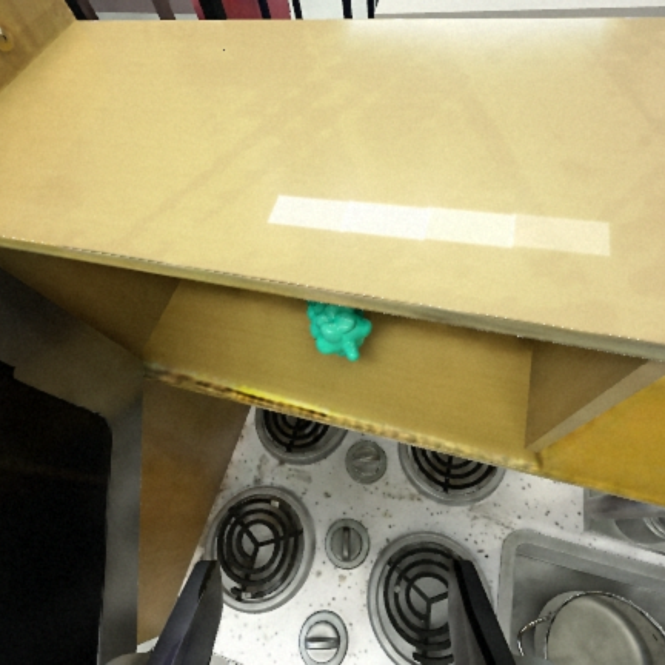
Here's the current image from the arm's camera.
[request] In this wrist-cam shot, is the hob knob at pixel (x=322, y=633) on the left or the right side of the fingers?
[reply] left
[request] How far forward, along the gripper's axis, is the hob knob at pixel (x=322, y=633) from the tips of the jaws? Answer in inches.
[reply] 8.9
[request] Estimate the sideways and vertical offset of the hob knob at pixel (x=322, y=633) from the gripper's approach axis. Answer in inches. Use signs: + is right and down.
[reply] (-0.8, 11.7)
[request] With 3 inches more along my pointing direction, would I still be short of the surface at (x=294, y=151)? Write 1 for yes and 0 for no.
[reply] 0
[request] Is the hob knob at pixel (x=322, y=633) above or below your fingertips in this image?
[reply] below
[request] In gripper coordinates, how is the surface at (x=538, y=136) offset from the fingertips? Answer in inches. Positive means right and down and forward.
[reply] (2.8, -5.5, 1.5)
